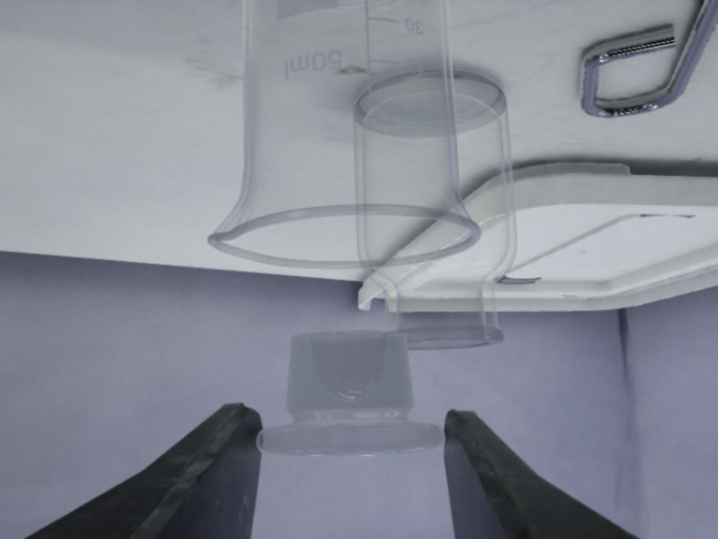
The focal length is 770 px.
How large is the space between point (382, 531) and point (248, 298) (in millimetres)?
188

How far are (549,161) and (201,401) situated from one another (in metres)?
0.277

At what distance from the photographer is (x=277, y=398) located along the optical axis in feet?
1.667

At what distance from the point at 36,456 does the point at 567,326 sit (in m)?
0.452

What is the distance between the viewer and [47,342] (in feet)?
1.417

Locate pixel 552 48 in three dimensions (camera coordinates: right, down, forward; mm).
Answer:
(52, -59, 206)

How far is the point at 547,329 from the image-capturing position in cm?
66.9

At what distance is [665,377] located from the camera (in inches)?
27.47

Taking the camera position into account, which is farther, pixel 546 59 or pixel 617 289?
pixel 617 289

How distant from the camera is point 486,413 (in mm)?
611

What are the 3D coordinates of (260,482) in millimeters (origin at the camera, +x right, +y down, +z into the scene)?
(-63, 136, 490)

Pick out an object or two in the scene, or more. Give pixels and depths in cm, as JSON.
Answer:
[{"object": "small translucent stopper", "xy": [371, 379], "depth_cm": 13.8}, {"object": "clear beaker", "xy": [330, 167], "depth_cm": 13.0}]

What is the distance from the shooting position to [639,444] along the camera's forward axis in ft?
2.335

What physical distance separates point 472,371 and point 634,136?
360 millimetres

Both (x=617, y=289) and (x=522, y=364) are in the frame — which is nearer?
(x=617, y=289)

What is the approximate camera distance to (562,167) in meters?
0.296

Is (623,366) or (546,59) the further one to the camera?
(623,366)

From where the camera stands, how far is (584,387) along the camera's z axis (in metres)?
0.683
